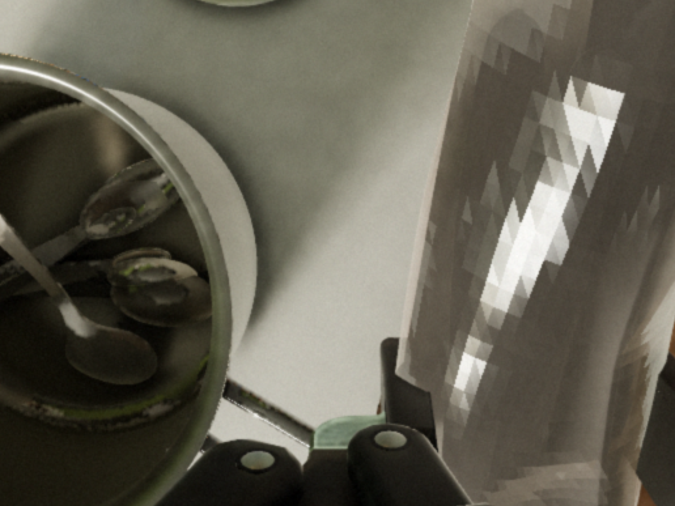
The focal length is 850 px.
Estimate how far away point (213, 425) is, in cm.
38.0
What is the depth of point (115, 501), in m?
0.284
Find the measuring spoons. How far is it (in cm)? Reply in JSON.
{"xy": [152, 284], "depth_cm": 36.4}
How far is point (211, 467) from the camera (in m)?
0.110
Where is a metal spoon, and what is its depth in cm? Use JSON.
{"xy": [117, 349], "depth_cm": 34.7}
